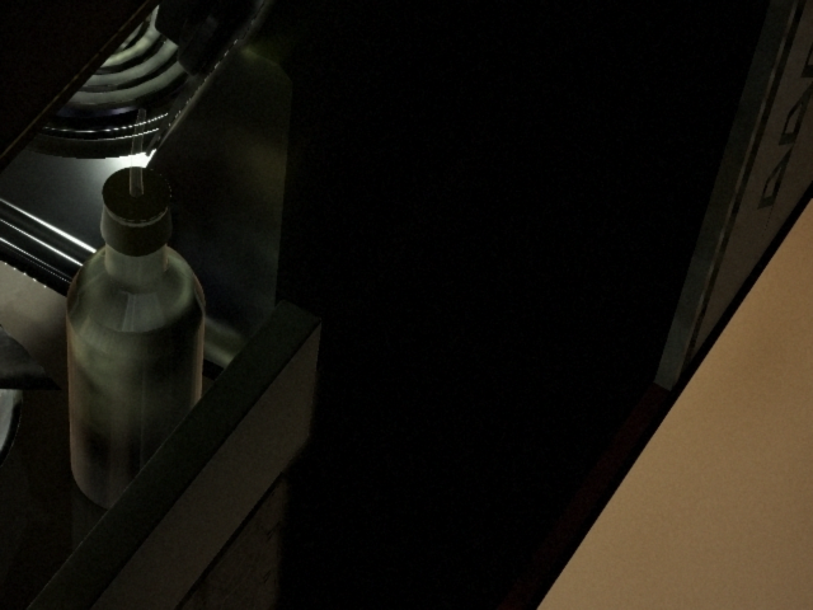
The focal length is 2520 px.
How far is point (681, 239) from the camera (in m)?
2.180
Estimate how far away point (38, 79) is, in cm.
81.3
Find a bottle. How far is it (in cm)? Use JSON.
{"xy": [139, 404], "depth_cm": 117.7}
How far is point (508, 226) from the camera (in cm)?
158.0
